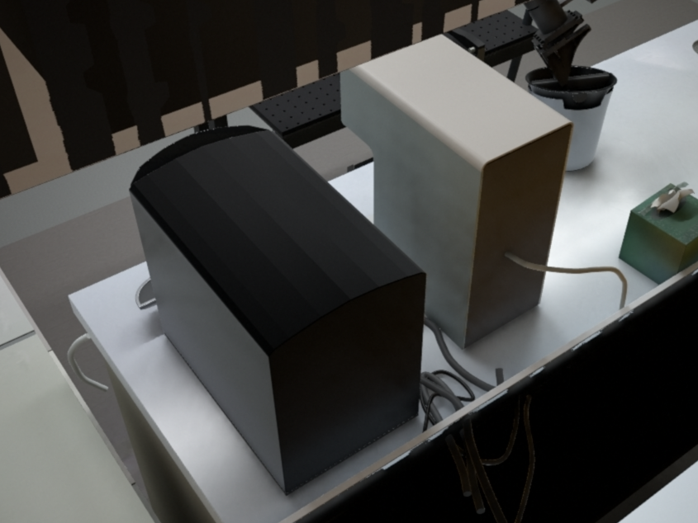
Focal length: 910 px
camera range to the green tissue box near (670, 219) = 1.51 metres
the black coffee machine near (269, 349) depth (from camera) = 1.06 metres
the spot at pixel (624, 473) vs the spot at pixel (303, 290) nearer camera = the spot at pixel (303, 290)
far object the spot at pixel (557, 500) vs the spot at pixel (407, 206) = the spot at pixel (557, 500)
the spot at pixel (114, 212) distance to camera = 3.01 metres
